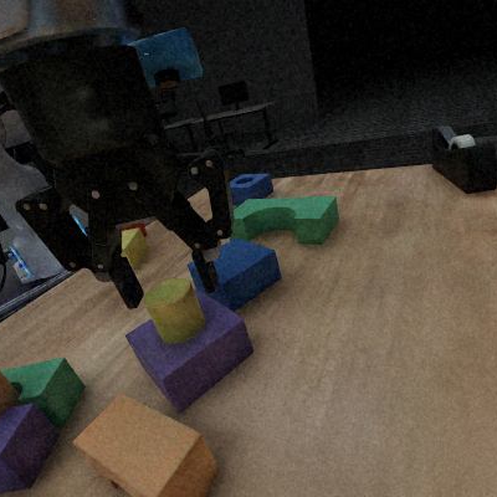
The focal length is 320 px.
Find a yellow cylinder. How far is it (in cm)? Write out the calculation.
Location: (178, 323)
Endpoints: (161, 282), (190, 339)
Span in pixels = sqrt((190 - 161)^2 + (339 - 282)^2) = 64 px
Real span ≈ 5.2 cm
Depth = focal length * real span / span in pixels = 320 * 5.2 / 64 = 26.0 cm
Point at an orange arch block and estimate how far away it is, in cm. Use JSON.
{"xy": [139, 455], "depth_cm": 17.7}
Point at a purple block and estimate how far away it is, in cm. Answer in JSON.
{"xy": [210, 357], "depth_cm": 24.9}
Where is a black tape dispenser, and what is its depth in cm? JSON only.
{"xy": [457, 163], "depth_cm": 47.1}
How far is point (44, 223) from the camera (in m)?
0.217
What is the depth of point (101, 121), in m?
0.170
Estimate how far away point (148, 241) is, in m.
0.571
